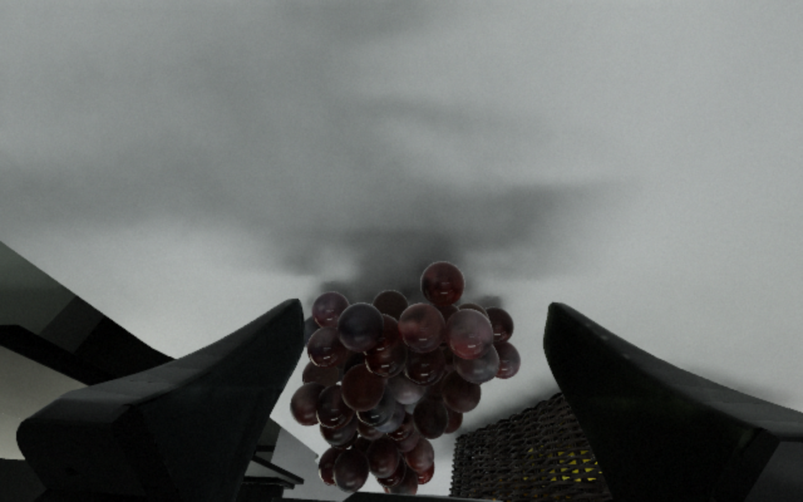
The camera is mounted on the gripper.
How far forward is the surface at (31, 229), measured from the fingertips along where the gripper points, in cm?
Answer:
2 cm
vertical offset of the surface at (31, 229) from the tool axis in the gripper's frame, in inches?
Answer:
1 in up
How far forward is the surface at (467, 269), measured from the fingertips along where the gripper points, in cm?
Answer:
3 cm
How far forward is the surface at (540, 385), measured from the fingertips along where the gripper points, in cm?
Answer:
9 cm
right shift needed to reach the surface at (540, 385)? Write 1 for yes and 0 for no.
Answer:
1
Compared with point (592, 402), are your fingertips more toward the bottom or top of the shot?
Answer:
top
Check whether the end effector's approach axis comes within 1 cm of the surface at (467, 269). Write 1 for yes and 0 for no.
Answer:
0
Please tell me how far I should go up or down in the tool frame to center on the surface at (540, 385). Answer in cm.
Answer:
12 cm down
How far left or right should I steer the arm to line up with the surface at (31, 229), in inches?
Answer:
7 in left
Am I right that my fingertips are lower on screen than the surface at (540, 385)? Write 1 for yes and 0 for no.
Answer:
0
